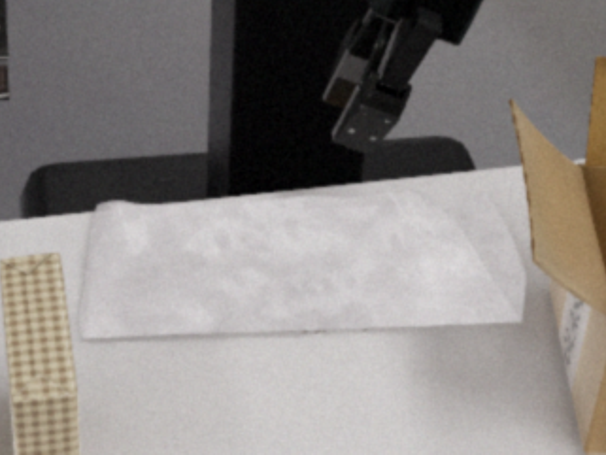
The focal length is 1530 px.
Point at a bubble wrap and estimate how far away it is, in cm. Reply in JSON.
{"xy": [314, 280], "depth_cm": 94.0}
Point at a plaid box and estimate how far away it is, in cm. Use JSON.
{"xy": [34, 393], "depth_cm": 71.5}
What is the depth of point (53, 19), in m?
2.518
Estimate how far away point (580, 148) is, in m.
2.427
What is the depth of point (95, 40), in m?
2.486
